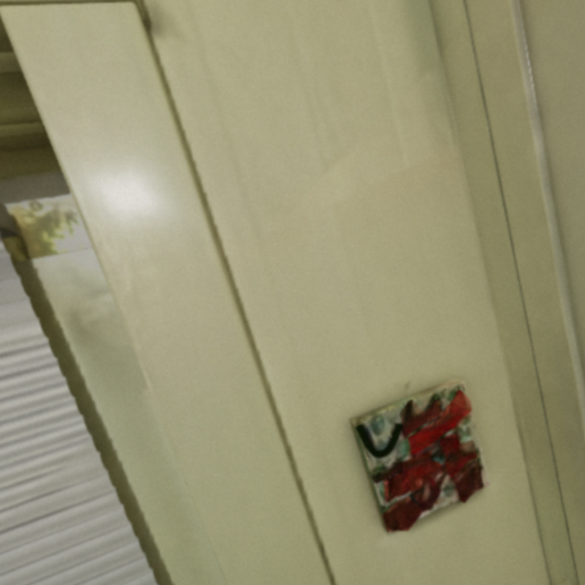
The actual distance between the spot at pixel (222, 62) and the spot at pixel (362, 275) is close to 216 mm.
Between the spot at pixel (163, 251) and the spot at pixel (127, 54), the distance is 147 mm.
The camera is separated from the spot at pixel (85, 91) by 326 mm.
